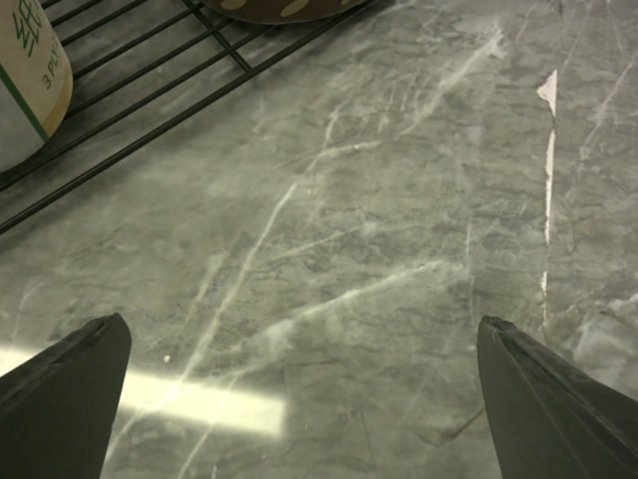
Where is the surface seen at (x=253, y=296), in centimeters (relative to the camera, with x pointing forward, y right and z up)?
(27.7, -2.9, -2.5)

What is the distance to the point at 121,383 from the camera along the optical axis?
0.472ft

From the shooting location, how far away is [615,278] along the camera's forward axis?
0.285 m

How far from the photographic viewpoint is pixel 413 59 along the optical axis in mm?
331

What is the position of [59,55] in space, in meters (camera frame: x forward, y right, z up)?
(0.279, -0.117, 0.083)

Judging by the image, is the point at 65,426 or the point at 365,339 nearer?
the point at 65,426

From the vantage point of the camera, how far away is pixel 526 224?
29.4 centimetres

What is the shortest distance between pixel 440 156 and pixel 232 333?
132 mm

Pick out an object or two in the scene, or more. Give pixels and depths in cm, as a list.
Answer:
- black wire rack (163, 26): 31.6 cm

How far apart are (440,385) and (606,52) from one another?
0.204 metres

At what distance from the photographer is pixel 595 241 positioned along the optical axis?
0.292m

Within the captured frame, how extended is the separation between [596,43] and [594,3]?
28mm

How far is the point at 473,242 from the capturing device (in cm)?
29.0

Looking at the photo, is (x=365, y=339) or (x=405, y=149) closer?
(x=365, y=339)

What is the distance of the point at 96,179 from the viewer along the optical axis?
0.977 feet

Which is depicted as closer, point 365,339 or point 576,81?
point 365,339

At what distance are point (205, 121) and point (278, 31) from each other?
2.69 inches

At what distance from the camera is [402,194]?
29.9 centimetres
